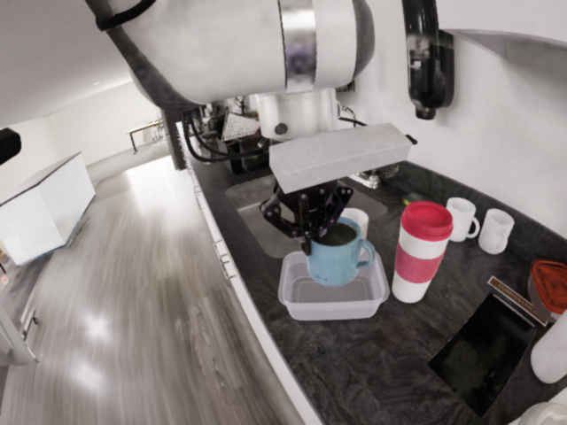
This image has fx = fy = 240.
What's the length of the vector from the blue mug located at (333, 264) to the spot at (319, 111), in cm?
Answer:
The real-world distance between the blue mug located at (333, 264) and the spot at (319, 111) is approximately 20.9 centimeters.
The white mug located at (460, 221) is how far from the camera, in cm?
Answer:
Measured from the camera, the white mug located at (460, 221) is 48.0 centimeters away.
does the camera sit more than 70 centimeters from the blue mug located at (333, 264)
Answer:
no
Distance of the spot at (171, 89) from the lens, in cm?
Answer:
Relative to the camera, the spot at (171, 89) sits at a depth of 13.3 centimeters.
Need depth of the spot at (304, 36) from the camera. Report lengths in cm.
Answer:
From the look of it, the spot at (304, 36) is 11.4 centimeters from the camera.
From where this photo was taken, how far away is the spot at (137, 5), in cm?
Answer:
The spot at (137, 5) is at a depth of 6.9 centimeters.
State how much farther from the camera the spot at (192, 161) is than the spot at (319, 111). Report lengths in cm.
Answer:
The additional distance from the camera to the spot at (192, 161), beyond the spot at (319, 111), is 114.2 centimeters.
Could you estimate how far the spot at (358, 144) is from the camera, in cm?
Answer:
Seen from the camera, the spot at (358, 144) lies at a depth of 20.0 centimeters.
